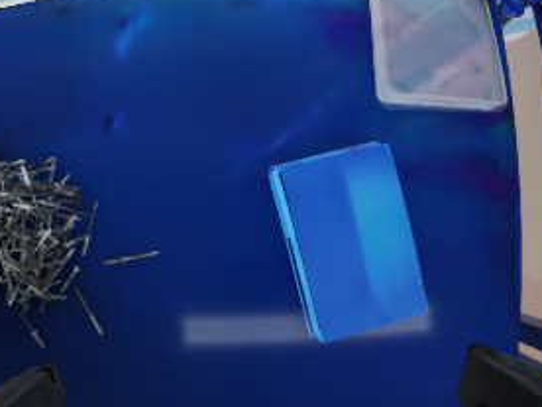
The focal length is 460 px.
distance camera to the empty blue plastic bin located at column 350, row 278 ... 12.8 inches.
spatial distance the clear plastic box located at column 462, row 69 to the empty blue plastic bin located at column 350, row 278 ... 8.5 inches.
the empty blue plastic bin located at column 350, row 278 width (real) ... 3.8 inches.
